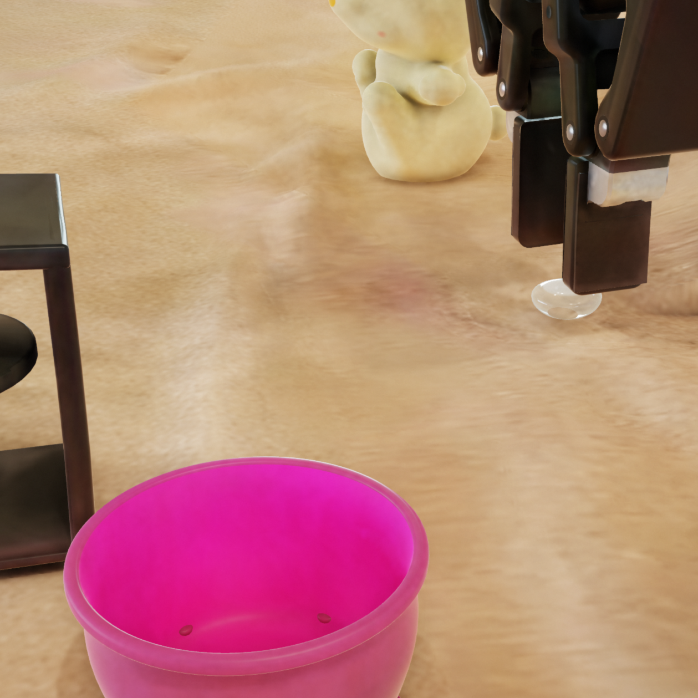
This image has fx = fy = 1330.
For this image, determine the depth of point (556, 88). A rough figure will do.
=> Looks like 37 cm.
For this image, determine the depth of point (348, 314). A rough figure will do.
=> Looks like 39 cm.
For this image, determine the depth of point (373, 37). A rough figure will do.
=> Looks like 45 cm.
For this image, determine the depth of point (14, 429). A rough figure will do.
=> Looks like 33 cm.
For this image, determine the depth of point (513, 440). A rough figure will do.
=> Looks like 32 cm.
